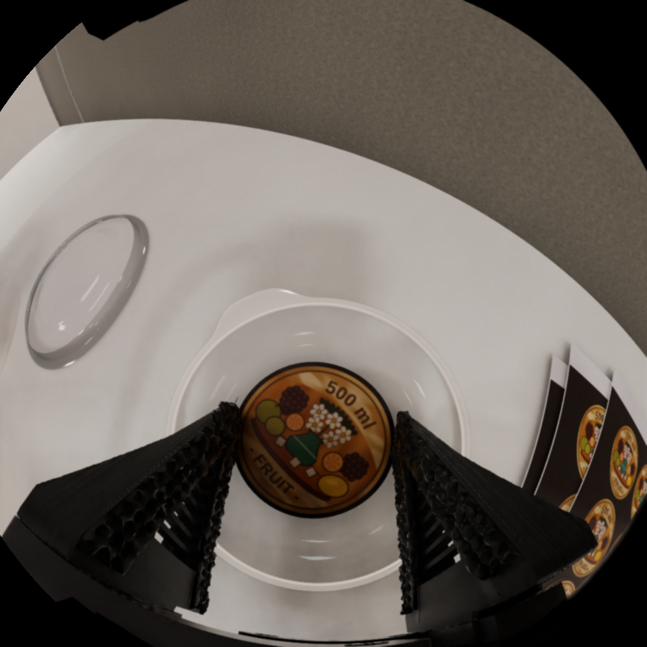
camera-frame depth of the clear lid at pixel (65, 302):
0.13 m.
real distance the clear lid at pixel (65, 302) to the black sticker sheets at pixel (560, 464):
0.35 m.
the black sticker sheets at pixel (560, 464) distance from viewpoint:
0.10 m.
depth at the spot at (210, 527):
0.06 m.
